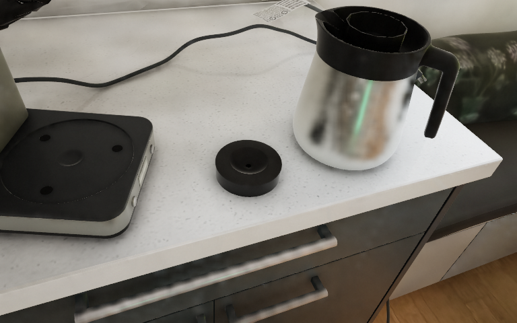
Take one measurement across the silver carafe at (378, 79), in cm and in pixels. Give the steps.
True size ≈ 20.3 cm
Edge pixels: (359, 170), (393, 12)
Size in the image = √((393 - 359)² + (170 - 12)²) = 162 px
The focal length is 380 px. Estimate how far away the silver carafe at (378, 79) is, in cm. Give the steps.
Depth = focal length · true size / size in the image = 380 · 20.3 / 162 = 47.6 cm
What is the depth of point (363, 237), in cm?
62.1
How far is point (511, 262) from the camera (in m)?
1.535
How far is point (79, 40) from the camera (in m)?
0.730
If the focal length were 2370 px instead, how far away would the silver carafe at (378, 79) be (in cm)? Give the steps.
Depth = focal length · true size / size in the image = 2370 · 20.3 / 162 = 297.0 cm
